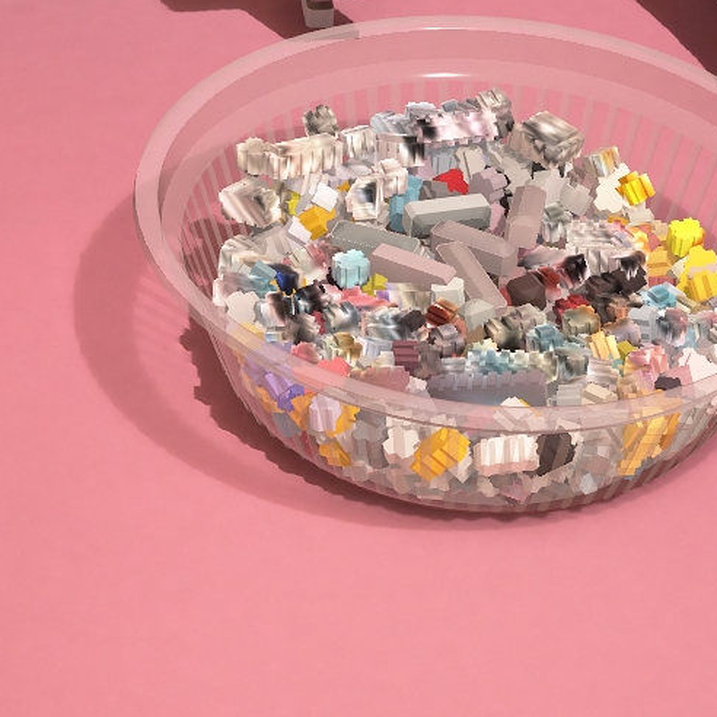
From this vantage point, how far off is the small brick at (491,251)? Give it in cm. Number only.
78.2
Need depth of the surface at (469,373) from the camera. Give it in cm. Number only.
74.8
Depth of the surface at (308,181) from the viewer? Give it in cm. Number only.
79.8
